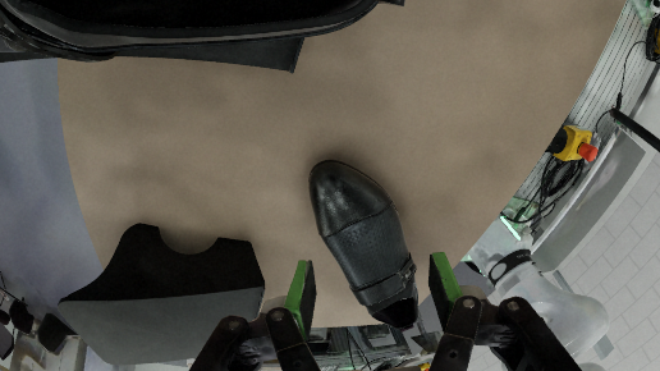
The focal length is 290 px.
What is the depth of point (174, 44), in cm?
6.9
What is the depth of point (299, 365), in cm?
8.0
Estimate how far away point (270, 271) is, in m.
0.378
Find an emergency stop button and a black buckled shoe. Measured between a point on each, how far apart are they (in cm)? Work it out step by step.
Emergency stop button: pixel (573, 137), depth ≈ 51.2 cm
Black buckled shoe: pixel (354, 237), depth ≈ 29.5 cm
Difference across the image ≈ 47.8 cm
Depth difference = 51.2 − 29.5 = 21.7 cm
Total distance = √(difference across the image² + depth difference²) = √(47.8² + 21.7²) = 52.5 cm
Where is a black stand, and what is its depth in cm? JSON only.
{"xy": [166, 289], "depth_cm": 23.1}
